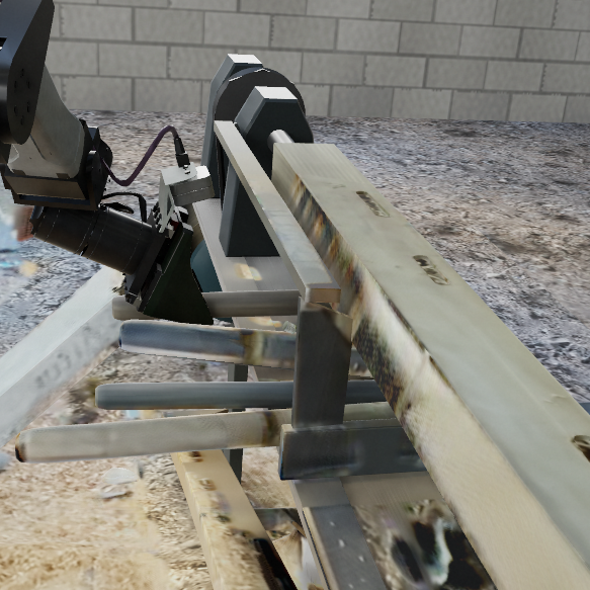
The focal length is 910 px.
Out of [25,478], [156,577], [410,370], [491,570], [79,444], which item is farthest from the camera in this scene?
[25,478]

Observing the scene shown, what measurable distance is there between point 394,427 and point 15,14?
17.06 inches

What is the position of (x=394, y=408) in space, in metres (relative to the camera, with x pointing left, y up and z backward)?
(-0.069, -0.079, -0.632)

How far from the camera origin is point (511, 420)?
0.499 m

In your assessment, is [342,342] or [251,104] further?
[251,104]

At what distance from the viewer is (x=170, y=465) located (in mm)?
2128

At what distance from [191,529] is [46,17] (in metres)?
1.389

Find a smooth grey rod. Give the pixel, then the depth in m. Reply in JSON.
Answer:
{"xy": [183, 399], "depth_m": 0.842}

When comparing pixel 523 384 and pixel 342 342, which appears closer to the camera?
pixel 523 384

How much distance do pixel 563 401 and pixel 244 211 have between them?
0.727 m

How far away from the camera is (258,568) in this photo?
0.942 metres

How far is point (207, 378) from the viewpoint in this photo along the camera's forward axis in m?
2.539

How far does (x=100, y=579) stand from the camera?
1.641m

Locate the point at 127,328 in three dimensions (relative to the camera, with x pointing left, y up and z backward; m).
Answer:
(0.165, -0.033, -0.890)

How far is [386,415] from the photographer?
0.818 meters

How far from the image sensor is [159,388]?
2.768 ft

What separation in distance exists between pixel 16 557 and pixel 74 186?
107.0 cm

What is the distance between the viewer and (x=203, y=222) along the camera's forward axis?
1.341 meters

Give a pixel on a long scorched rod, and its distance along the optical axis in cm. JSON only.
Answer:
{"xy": [211, 428], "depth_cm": 78.4}
